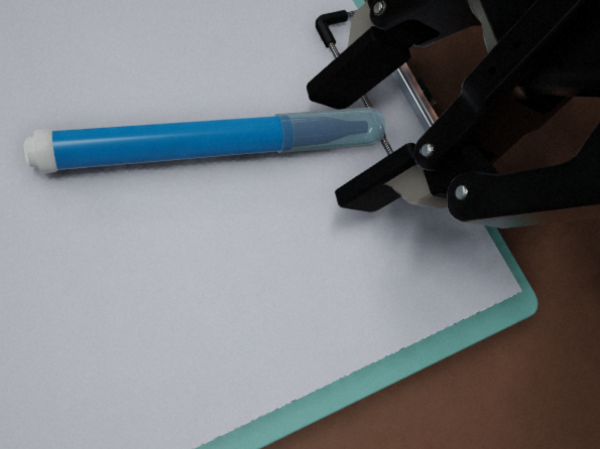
**How far is the blue marker @ (62, 150) located from pixel (464, 57)? I need it in centimetres. A rough figure will do. Return JSON.**
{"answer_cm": 20}

**Pixel (464, 57) — depth? I need it in centimetres. A rough figure will do. Return JSON.**
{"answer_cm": 30}

**In this image, which is closer: the blue marker @ (62, 150) or pixel (262, 164)? Return JSON.**
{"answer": "blue marker @ (62, 150)"}

**What's the z-distance of pixel (174, 435) from the camera? I need it in centimetres. A rough figure will do. Return JSON.**
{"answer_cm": 19}

